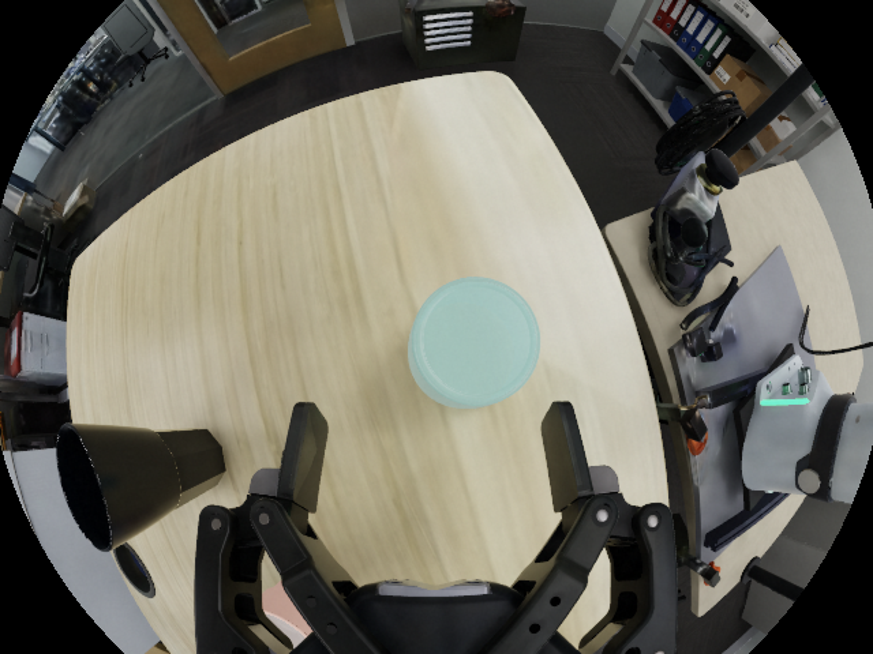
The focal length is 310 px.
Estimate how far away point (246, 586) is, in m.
0.063
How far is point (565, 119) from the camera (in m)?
1.286
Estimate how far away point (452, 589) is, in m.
0.062
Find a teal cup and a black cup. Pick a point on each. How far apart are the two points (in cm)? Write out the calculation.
Teal cup: pixel (486, 364), depth ~ 12.8 cm
Black cup: pixel (116, 469), depth ~ 8.8 cm
Gap across the image ~ 19.8 cm
Depth gap = 12.8 - 8.8 = 4.0 cm
Total distance = sqrt(gap across the image**2 + depth gap**2) = sqrt(19.8**2 + 4.0**2) = 20.2 cm
